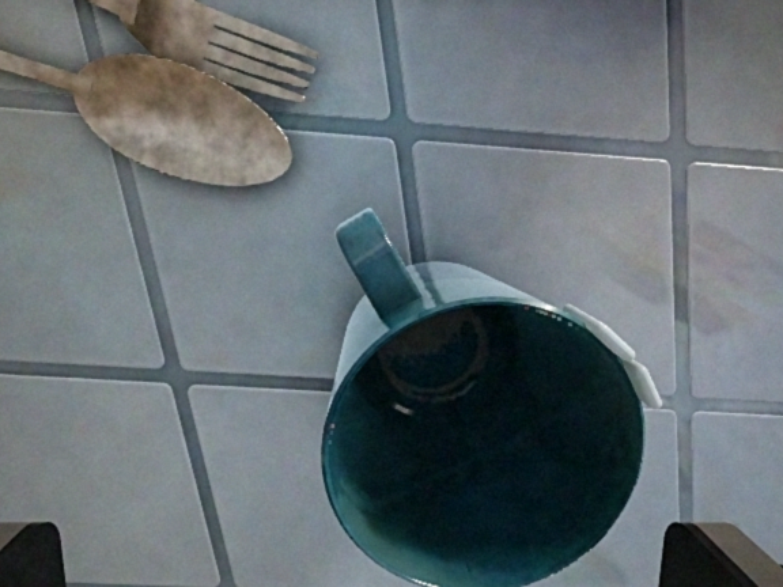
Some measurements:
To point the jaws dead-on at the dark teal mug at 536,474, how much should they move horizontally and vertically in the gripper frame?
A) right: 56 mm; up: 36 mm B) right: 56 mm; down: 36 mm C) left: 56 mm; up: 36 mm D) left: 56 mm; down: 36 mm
B)
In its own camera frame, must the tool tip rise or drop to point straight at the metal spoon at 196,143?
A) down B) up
B)
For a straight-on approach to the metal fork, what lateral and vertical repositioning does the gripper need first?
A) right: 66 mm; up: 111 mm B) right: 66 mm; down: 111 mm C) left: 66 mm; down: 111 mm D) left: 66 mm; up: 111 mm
D)
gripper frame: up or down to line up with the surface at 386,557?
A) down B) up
A)
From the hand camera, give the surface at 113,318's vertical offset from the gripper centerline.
Up: 4 mm
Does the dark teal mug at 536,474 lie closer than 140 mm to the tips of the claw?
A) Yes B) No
A)
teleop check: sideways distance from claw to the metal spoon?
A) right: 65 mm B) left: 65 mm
B)
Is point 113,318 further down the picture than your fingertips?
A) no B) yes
A)
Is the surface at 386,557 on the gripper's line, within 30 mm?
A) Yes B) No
B)
